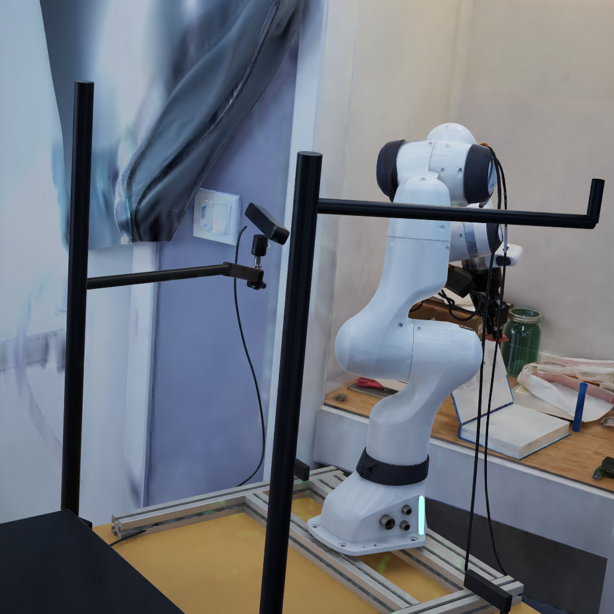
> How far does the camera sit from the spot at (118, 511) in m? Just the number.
3.37
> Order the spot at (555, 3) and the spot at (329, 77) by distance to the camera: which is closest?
spot at (329, 77)
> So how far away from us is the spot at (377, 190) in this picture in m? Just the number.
3.08
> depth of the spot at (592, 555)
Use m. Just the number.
3.32
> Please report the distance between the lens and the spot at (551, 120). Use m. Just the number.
3.15
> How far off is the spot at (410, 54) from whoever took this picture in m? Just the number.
3.07
